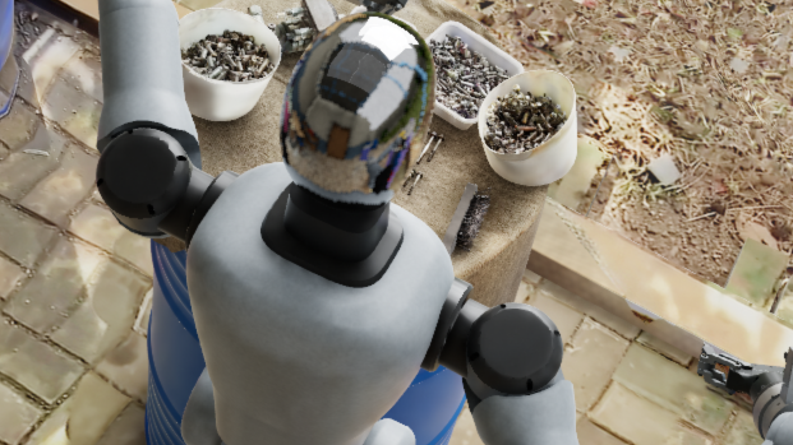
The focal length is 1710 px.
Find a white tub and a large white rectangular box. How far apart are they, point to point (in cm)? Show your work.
White tub: at (557, 158), depth ≈ 240.5 cm
Large white rectangular box: at (441, 32), depth ≈ 253.8 cm
Gap across the image ≈ 25.8 cm
Depth gap = 253.8 - 240.5 = 13.3 cm
Straight-line distance = √(gap across the image² + depth gap²) = √(25.8² + 13.3²) = 29.0 cm
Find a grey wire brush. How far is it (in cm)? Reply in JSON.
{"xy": [469, 199], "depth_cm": 238.5}
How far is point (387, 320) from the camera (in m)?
1.72
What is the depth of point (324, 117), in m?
1.52
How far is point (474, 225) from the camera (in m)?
2.37
